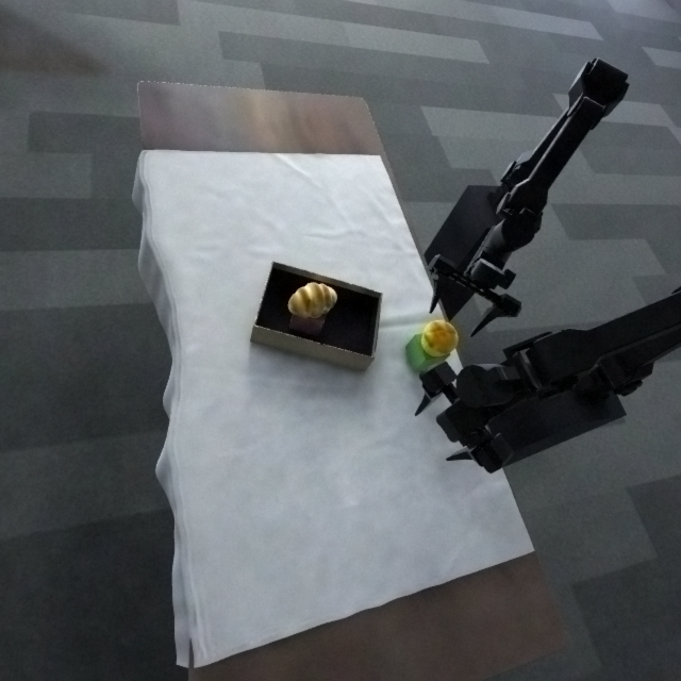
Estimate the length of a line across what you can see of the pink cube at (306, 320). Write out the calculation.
Actual size ≈ 6.2 cm
Edges: (291, 317), (322, 324)
Size in pixels = √((322 - 291)² + (324 - 317)²) = 32 px
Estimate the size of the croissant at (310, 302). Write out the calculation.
Actual size ≈ 7.9 cm
Edges: (298, 315), (327, 286)
Size in pixels = √((327 - 298)² + (315 - 286)²) = 41 px
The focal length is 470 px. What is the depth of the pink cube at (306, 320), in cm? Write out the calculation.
Depth = focal length · actual size / size in pixels = 470 · 6.2 / 32 = 91.1 cm
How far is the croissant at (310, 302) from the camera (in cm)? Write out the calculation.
Depth = focal length · actual size / size in pixels = 470 · 7.9 / 41 = 90.6 cm
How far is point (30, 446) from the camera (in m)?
1.416
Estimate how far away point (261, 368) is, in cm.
89.8
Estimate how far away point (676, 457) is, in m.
2.002
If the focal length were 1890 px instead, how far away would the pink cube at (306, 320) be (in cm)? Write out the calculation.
Depth = focal length · actual size / size in pixels = 1890 · 6.2 / 32 = 366.2 cm
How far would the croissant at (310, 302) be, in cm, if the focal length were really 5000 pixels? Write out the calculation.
Depth = focal length · actual size / size in pixels = 5000 · 7.9 / 41 = 963.4 cm
